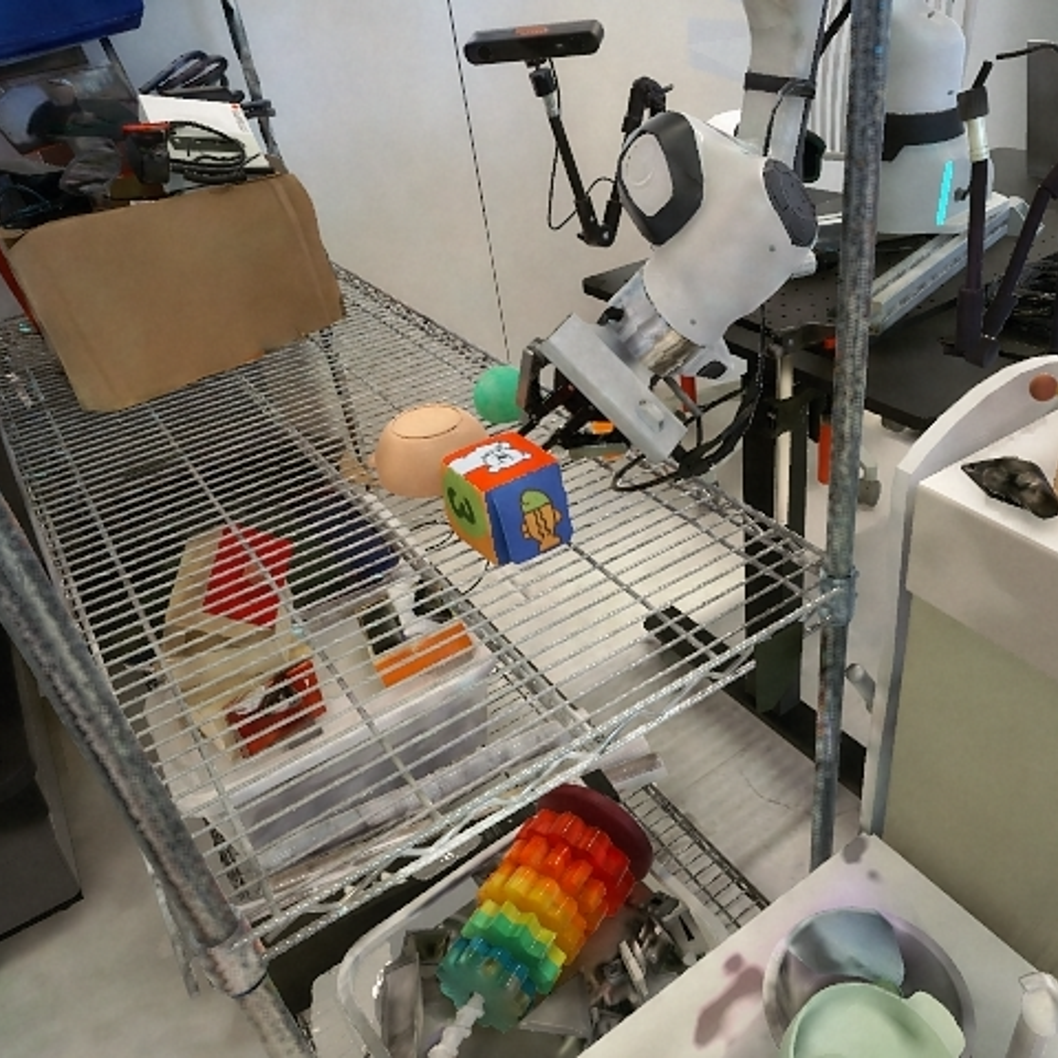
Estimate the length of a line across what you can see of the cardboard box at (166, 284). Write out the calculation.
Real size ≈ 35.8 cm
Edge pixels: (37, 326), (319, 236)
Size in the image = √((319 − 37)² + (326 − 236)²) = 296 px
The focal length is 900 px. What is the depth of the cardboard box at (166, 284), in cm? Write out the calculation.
Depth = focal length × real size / size in the image = 900 × 35.8 / 296 = 108.9 cm
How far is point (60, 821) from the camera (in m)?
1.383
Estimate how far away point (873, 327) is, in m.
1.019
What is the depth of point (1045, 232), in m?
1.283
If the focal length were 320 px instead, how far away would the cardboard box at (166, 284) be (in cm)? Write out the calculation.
Depth = focal length × real size / size in the image = 320 × 35.8 / 296 = 38.7 cm
